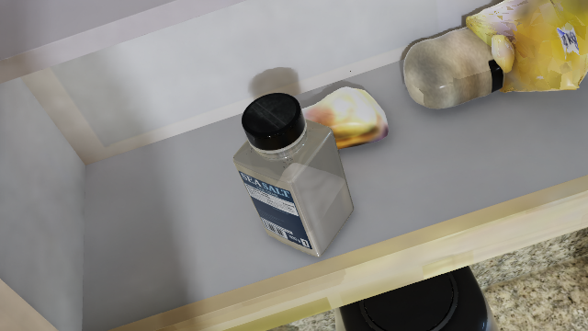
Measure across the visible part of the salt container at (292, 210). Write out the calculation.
Actual size ~ 9.6 cm
Opposite edges: (255, 208), (345, 175)
Size in the image = sqrt((345 - 255)**2 + (208 - 175)**2) = 96 px
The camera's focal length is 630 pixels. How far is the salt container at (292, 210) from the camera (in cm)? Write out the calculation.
Distance from the camera = focal length * actual size / size in the image = 630 * 9.6 / 96 = 63.0 cm
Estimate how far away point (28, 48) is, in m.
0.448
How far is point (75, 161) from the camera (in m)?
0.802
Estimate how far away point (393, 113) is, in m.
0.759
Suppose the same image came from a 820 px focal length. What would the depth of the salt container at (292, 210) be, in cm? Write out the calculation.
Distance from the camera = focal length * actual size / size in the image = 820 * 9.6 / 96 = 82.0 cm
